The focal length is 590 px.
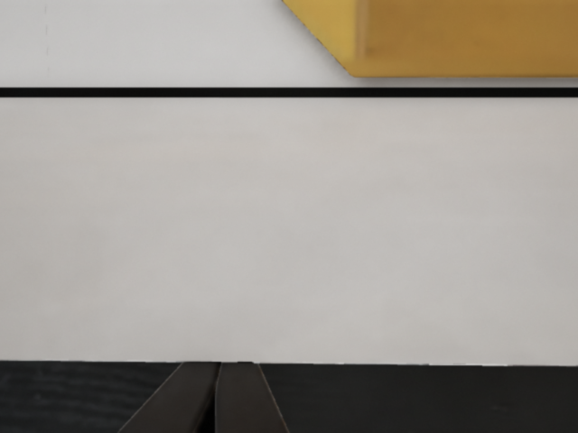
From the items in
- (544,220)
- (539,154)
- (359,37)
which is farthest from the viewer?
(359,37)

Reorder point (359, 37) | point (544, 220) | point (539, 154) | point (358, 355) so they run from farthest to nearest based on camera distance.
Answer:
point (359, 37)
point (539, 154)
point (544, 220)
point (358, 355)

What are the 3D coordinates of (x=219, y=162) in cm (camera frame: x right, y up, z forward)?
(-1.7, 1.3, 14.2)

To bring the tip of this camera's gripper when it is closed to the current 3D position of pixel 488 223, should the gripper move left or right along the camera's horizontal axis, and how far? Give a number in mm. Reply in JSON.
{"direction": "right", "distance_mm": 52}

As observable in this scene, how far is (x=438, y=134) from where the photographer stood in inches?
5.96

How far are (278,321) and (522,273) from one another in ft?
0.152

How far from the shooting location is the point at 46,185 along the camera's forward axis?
5.35 inches

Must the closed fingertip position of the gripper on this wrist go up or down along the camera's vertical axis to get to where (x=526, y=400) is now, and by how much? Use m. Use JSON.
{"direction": "down", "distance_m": 0.030}

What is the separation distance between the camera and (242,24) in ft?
0.557

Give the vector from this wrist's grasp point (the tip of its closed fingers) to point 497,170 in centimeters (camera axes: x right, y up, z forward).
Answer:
(6.0, 3.8, 3.2)

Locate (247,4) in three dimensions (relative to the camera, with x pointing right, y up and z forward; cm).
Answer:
(-1.2, 6.0, 16.9)

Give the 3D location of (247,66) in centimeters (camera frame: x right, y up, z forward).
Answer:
(-1.2, 4.3, 17.1)

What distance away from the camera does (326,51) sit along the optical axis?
17.0 cm

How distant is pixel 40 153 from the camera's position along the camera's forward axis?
147 mm

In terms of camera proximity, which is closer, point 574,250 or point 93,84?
point 574,250

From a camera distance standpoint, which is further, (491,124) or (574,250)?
(491,124)

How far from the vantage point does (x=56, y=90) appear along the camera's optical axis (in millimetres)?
176

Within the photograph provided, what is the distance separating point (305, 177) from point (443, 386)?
0.287 ft

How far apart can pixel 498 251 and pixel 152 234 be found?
0.225 feet

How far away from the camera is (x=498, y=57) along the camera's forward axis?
0.538 ft

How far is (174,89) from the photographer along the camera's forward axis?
0.572 ft

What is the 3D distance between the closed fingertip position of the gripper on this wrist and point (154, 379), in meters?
0.087

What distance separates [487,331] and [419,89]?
0.303 feet

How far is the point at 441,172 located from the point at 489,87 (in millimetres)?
49

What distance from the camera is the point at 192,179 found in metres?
0.137

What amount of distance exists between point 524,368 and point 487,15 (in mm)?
105

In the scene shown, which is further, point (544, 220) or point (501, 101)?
point (501, 101)
